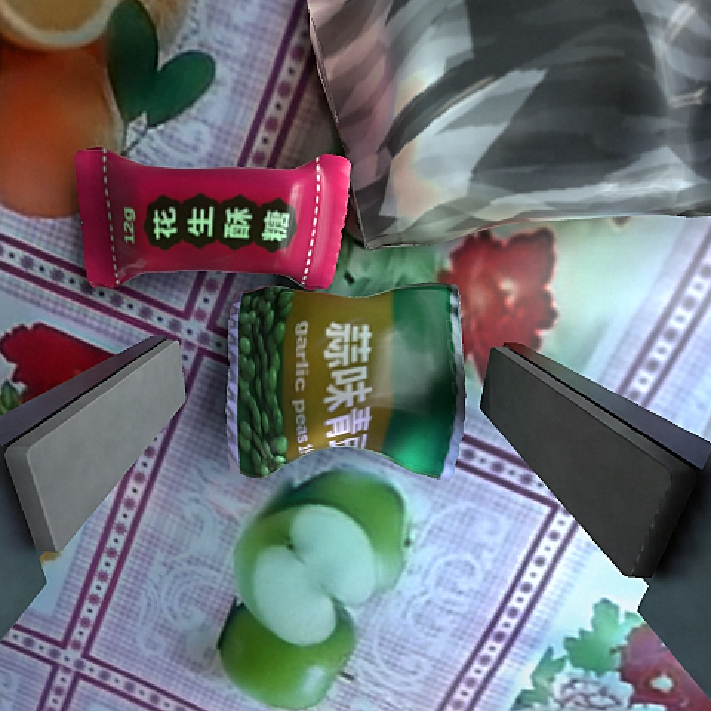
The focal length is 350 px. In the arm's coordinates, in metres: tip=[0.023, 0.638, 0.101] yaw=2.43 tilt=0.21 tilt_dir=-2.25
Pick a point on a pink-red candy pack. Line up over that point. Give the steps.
Pink-red candy pack: at (304, 221)
Going straight down, the gripper lands at: (330, 366)
Gap right in the image: about -0.007 m
Gap up in the image: about 0.037 m
Image right, in the arm's axes = (cos(yaw), sin(yaw)) = (cos(2.43), sin(2.43)) = (-0.757, 0.653)
Image up, in the arm's axes = (-sin(yaw), cos(yaw)) = (-0.653, -0.757)
Move = gap right * image right + gap up * image up = -0.007 * (-0.757, 0.653) + 0.037 * (-0.653, -0.757) = (-0.019, -0.033) m
New position = tip + move = (0.023, 0.638) + (-0.019, -0.033) = (0.004, 0.605) m
Distance to move = sqrt((-0.019)^2 + (-0.033)^2) = 0.038 m
Lined up already (within 0.02 m)? 0.038 >= 0.02, so no
